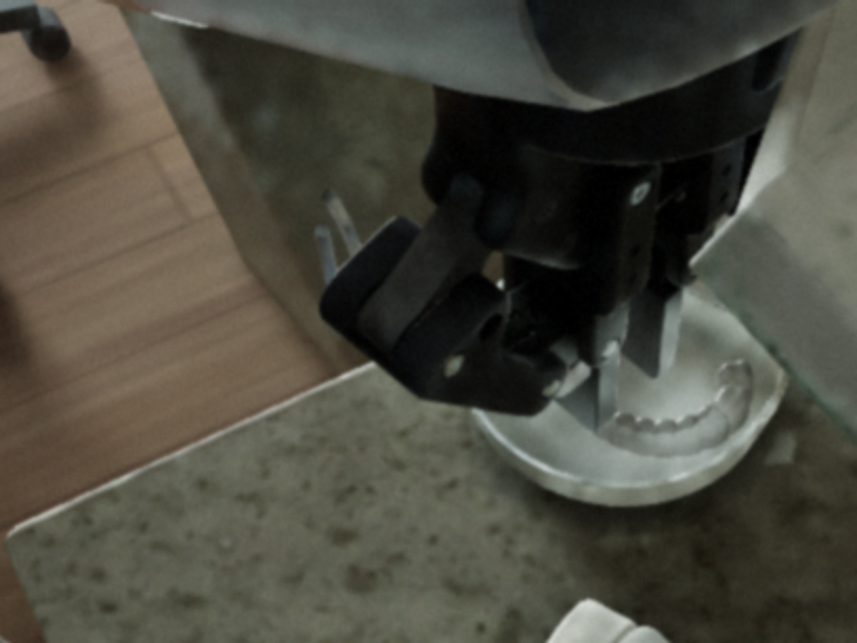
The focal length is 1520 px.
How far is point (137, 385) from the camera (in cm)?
148.5
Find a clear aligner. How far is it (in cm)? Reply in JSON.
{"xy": [690, 431], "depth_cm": 38.0}
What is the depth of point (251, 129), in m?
1.06
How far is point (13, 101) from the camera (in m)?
1.68
